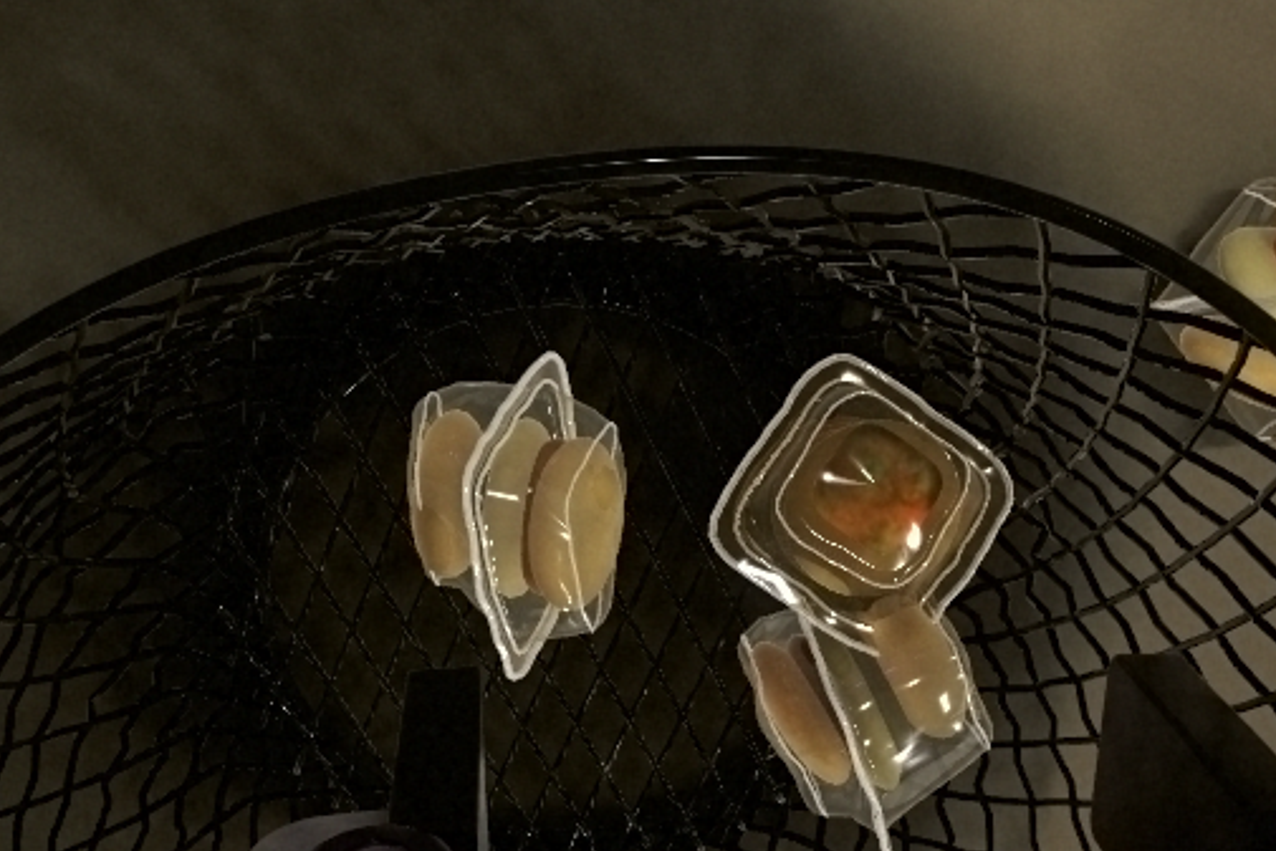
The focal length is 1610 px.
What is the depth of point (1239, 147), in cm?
24.8
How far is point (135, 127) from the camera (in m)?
0.237
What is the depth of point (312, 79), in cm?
23.6
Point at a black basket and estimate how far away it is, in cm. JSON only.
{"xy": [976, 188], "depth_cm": 14.1}
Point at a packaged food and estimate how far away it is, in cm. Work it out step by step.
Pixel: (870, 541)
Opposite edges: (760, 436), (967, 581)
Span in pixels = √((967 - 760)² + (581 - 436)²) = 253 px
Real span ≈ 4.0 cm
Depth = focal length × real span / span in pixels = 1610 × 4.0 / 253 = 25.5 cm
